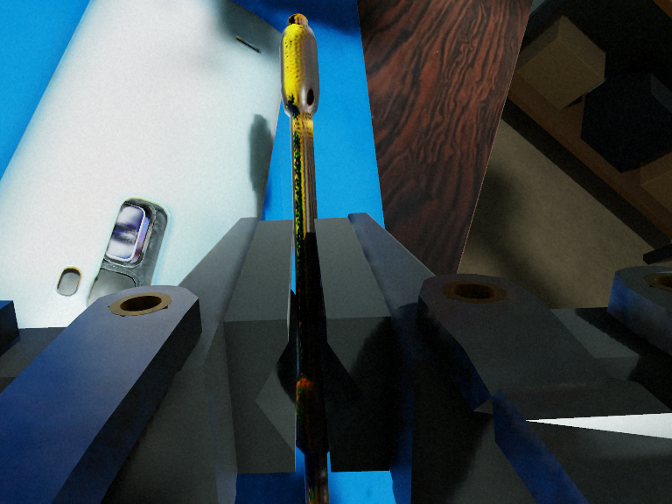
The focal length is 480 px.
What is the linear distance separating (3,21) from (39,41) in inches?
0.44

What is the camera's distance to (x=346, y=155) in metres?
0.197

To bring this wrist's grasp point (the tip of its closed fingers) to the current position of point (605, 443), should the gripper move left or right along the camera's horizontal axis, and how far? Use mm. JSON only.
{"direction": "right", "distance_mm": 22}

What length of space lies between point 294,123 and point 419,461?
0.092 m

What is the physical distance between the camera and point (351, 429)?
6.1 centimetres

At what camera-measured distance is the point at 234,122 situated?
15.9 cm

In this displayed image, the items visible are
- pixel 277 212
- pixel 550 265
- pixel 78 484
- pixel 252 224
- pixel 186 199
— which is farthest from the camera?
pixel 550 265

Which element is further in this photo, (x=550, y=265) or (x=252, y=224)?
(x=550, y=265)

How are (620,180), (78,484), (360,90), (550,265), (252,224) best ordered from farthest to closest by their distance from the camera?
1. (620,180)
2. (550,265)
3. (360,90)
4. (252,224)
5. (78,484)

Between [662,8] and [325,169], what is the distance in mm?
1511

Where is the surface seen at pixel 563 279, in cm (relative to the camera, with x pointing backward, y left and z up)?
(-158.8, -70.5, -8.6)

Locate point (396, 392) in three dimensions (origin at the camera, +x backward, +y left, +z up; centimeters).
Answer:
(-5.5, -0.7, -1.6)

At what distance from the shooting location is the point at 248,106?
165mm

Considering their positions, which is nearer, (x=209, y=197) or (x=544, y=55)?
(x=209, y=197)

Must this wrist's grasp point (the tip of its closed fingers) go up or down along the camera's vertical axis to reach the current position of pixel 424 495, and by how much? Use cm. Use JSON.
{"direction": "down", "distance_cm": 2.1}

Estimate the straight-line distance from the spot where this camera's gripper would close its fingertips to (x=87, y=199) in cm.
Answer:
6.2

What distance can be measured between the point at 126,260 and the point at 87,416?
0.344ft

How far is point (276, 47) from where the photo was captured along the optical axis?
186mm

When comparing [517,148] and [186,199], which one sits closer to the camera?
[186,199]

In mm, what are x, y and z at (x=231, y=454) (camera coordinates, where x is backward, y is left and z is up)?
(-58, 13, -25)

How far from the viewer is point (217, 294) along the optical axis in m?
0.062

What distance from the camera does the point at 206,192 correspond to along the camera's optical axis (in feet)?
0.467

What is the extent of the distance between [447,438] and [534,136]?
6.573 feet

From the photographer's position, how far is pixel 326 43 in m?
0.219

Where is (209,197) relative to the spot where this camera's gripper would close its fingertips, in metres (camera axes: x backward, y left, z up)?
(-0.034, 0.031, 0.020)

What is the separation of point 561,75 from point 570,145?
226mm

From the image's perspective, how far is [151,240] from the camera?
0.426 feet
